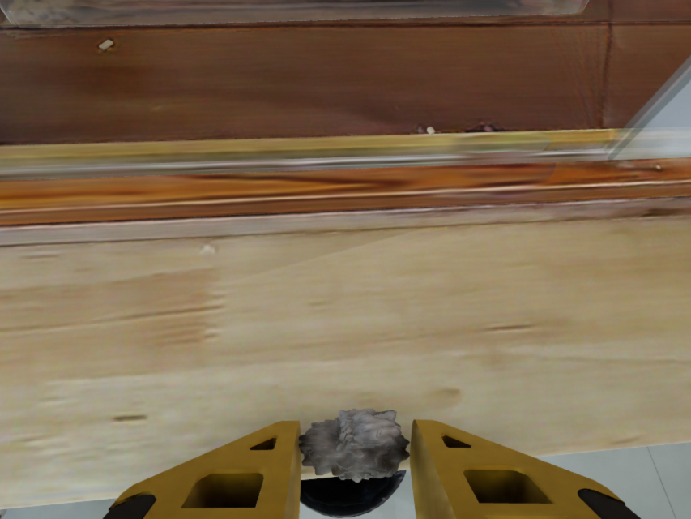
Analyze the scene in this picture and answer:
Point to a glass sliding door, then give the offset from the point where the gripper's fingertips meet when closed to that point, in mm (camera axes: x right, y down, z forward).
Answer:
(668, 83), offset (99, -95, 38)

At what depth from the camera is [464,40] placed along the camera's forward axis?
0.609 feet

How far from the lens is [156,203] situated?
13.0 centimetres

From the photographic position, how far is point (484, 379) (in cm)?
13.4

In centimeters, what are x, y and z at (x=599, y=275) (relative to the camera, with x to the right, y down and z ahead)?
(9.7, 0.6, 15.6)

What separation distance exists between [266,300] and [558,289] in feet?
0.355

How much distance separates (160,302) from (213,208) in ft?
0.125

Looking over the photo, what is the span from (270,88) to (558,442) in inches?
6.46

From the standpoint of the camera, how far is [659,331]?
5.79 inches

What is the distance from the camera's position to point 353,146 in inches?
5.64

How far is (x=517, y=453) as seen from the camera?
0.073 meters

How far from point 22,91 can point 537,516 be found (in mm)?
208

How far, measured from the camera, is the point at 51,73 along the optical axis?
0.521ft

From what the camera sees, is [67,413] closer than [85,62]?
Yes

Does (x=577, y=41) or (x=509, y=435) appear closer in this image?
(x=509, y=435)

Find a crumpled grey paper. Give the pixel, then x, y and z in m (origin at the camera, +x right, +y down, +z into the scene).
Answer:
(360, 456), at (0.003, 0.039, 0.080)

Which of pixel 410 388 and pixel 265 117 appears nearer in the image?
pixel 410 388

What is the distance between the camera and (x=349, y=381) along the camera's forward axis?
131 millimetres

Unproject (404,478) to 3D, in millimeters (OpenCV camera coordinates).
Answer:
(147, 550, 1008)
